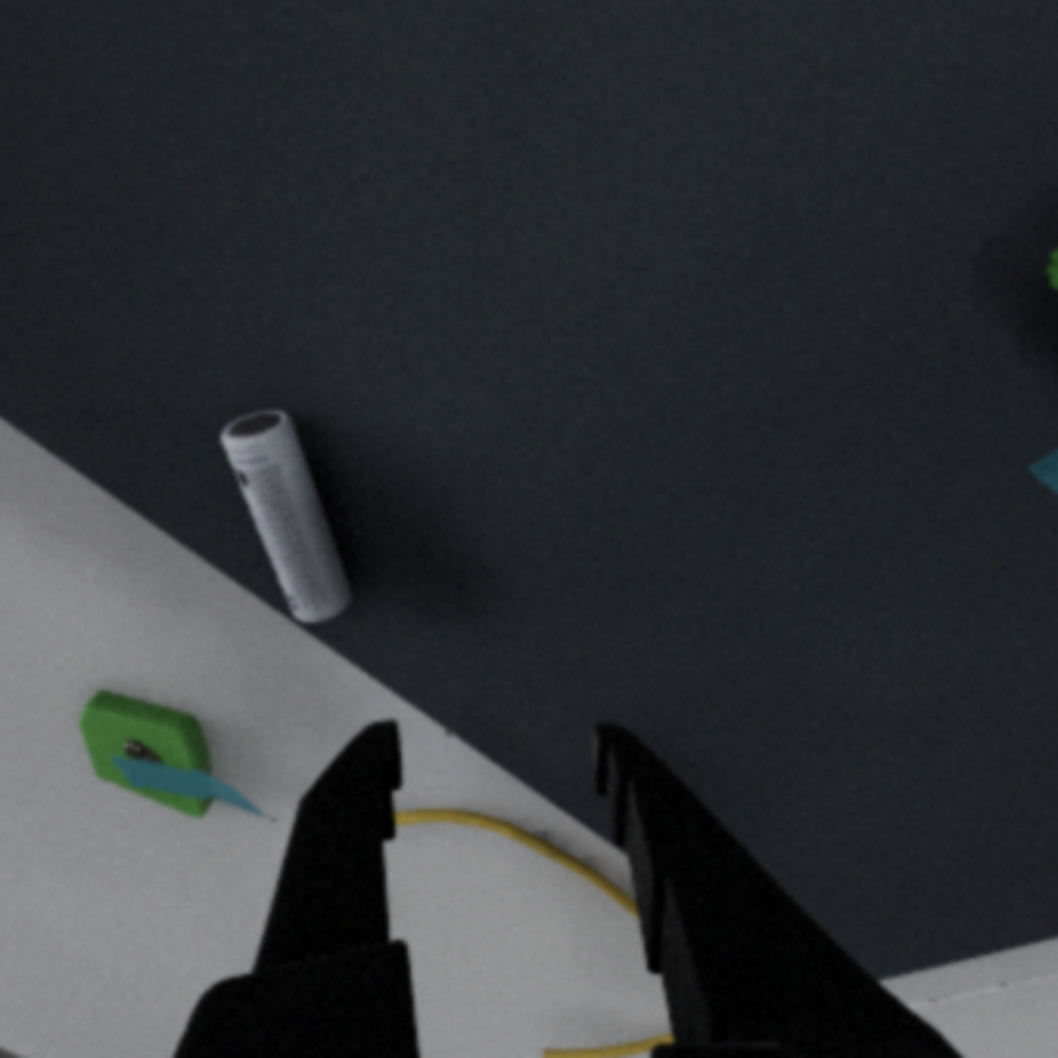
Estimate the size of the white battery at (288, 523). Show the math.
True span ~ 5.0 cm
Edge pixels: (251, 414), (322, 619)
Span in the image = sqrt((322 - 251)**2 + (619 - 414)**2) = 217 px
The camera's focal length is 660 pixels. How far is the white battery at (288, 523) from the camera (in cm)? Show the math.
Distance from the camera = focal length * true span / span in the image = 660 * 5.0 / 217 = 15.2 cm
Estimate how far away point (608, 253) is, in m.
0.114
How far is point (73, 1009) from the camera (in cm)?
40.4
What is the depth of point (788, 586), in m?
0.145
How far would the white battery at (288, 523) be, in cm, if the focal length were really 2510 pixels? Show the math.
Distance from the camera = focal length * true span / span in the image = 2510 * 5.0 / 217 = 57.8 cm
